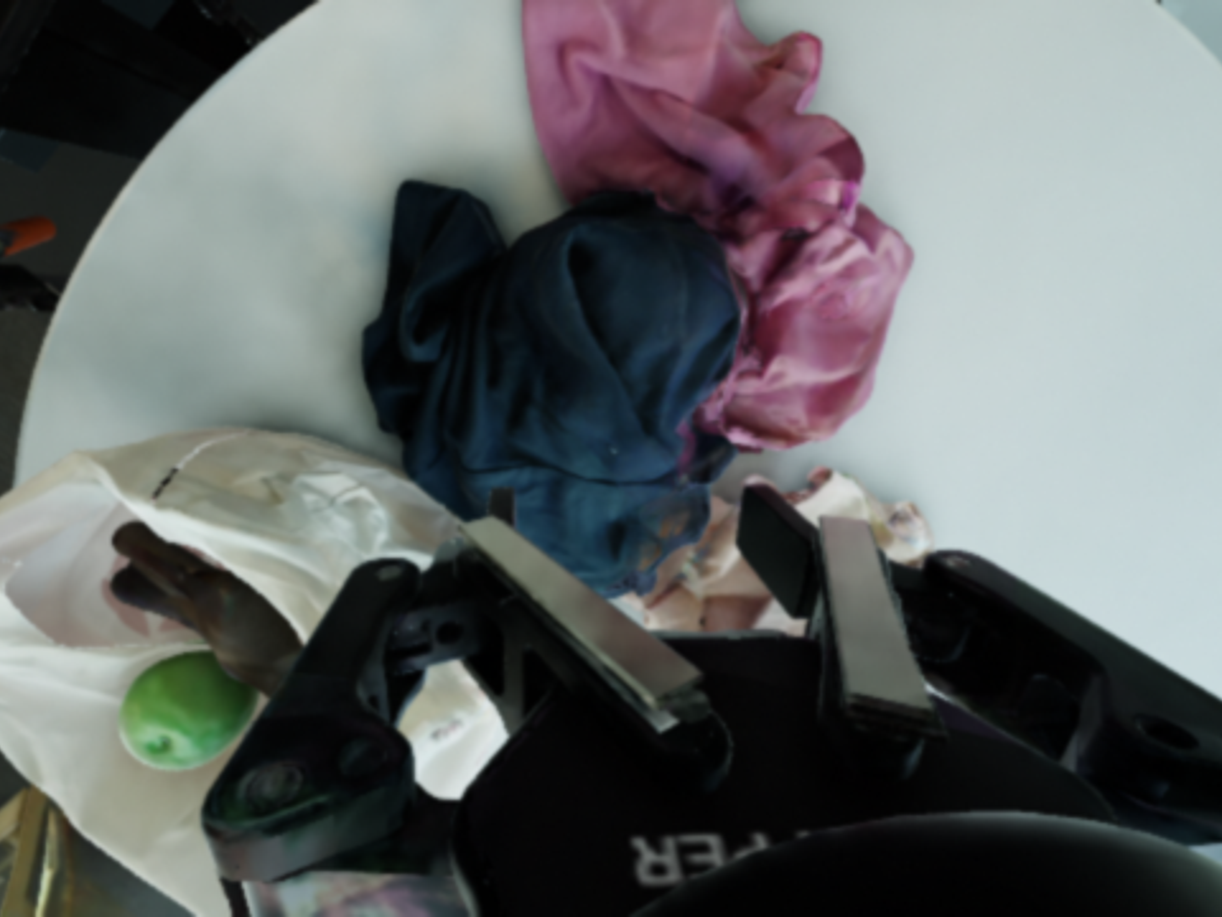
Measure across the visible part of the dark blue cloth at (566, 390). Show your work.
Real size: about 19.5 cm
Endpoints: (364, 382), (709, 397)
Apparent size = sqrt((709 - 364)^2 + (397 - 382)^2) = 345 px
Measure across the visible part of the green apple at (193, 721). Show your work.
Real size: about 7.6 cm
Endpoints: (140, 674), (226, 750)
Apparent size = sqrt((226 - 140)^2 + (750 - 674)^2) = 115 px
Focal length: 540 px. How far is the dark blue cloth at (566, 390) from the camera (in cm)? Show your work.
Depth = focal length * real size / apparent size = 540 * 19.5 / 345 = 30.5 cm
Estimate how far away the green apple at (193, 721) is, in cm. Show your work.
Depth = focal length * real size / apparent size = 540 * 7.6 / 115 = 35.7 cm
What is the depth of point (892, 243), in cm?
29.4
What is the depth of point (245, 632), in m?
0.32
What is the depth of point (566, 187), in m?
0.31
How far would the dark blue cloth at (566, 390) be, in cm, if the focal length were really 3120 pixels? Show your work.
Depth = focal length * real size / apparent size = 3120 * 19.5 / 345 = 176.3 cm
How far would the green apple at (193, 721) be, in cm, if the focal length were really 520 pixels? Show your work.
Depth = focal length * real size / apparent size = 520 * 7.6 / 115 = 34.4 cm
